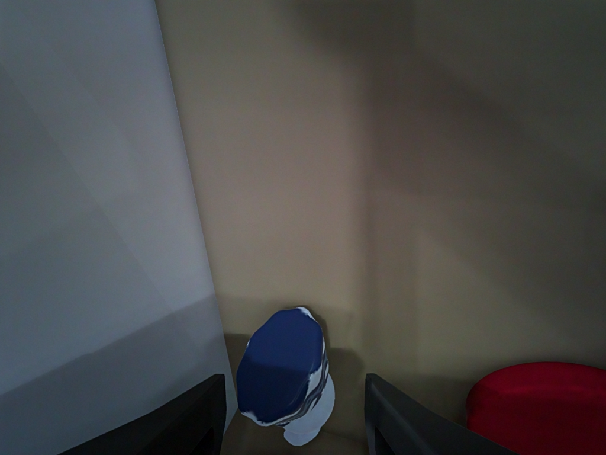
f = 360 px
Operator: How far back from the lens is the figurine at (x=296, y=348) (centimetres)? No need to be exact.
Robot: Depth: 9 centimetres.
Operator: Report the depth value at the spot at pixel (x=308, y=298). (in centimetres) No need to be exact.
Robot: 10 centimetres from the camera.
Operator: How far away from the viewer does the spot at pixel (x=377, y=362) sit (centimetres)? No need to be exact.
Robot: Somewhere near 11 centimetres.
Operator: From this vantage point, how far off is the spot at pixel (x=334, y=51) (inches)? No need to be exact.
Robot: The camera is 3 inches from the spot at pixel (x=334, y=51).
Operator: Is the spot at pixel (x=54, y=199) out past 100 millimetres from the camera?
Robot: Nope
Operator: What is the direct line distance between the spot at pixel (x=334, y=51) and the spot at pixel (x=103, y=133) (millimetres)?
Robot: 46 millimetres
